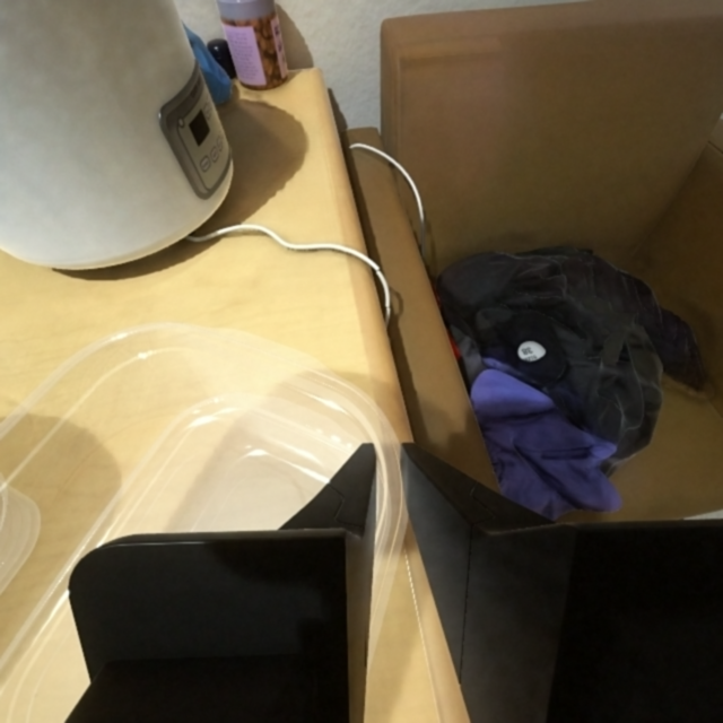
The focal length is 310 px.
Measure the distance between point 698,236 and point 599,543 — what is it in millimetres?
892

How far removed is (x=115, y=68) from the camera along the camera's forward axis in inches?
8.33

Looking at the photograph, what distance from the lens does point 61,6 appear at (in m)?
0.180

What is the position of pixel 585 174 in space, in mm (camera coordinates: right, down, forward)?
(406, -338, 553)

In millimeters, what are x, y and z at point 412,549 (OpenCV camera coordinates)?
(35, 126, 206)

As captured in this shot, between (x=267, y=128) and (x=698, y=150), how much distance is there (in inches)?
30.23

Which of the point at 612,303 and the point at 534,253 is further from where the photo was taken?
the point at 534,253

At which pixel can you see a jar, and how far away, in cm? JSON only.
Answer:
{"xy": [245, 34], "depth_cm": 45.3}

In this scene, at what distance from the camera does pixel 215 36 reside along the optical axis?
519mm

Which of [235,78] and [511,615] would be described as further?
[235,78]

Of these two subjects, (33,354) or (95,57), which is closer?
(95,57)

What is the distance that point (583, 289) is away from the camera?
560 mm

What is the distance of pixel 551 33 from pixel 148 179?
22.92 inches

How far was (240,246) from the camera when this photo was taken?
0.343 meters

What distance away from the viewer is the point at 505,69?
444 mm

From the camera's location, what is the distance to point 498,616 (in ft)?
0.153

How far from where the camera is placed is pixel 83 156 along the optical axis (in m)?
0.226

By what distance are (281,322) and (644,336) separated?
0.659m
